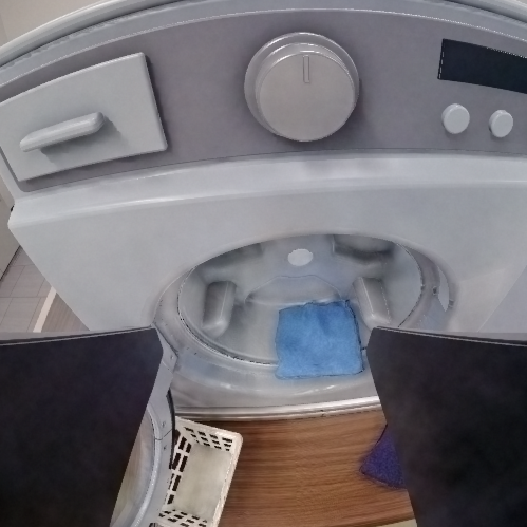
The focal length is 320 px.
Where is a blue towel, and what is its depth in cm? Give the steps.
Location: (299, 343)
Edge pixels: (274, 343), (359, 336)
Size in the image = √((359 - 274)² + (343 - 336)²) = 85 px
Actual size ≈ 10.2 cm
Depth = focal length · actual size / size in the image = 320 · 10.2 / 85 = 38.4 cm
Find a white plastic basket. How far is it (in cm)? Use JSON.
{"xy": [199, 501], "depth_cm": 33.3}
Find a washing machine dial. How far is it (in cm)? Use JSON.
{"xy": [280, 81], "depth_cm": 10.8}
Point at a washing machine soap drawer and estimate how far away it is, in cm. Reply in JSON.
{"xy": [54, 137], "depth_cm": 11.9}
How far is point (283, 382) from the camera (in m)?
0.371
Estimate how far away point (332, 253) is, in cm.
33.8
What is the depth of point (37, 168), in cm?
14.1
